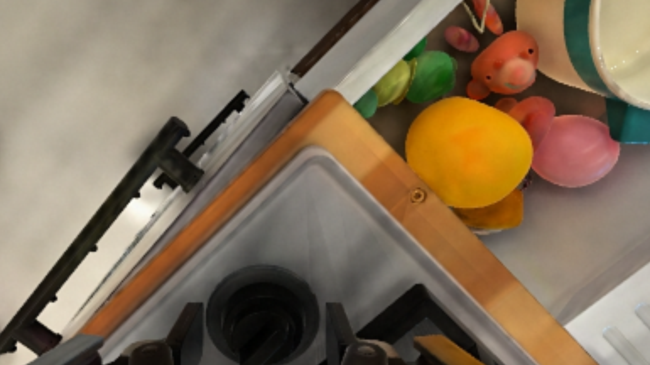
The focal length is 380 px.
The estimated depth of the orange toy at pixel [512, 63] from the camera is 22 cm.
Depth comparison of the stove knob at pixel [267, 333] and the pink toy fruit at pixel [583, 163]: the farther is the pink toy fruit.
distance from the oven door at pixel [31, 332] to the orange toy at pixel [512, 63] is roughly 34 cm
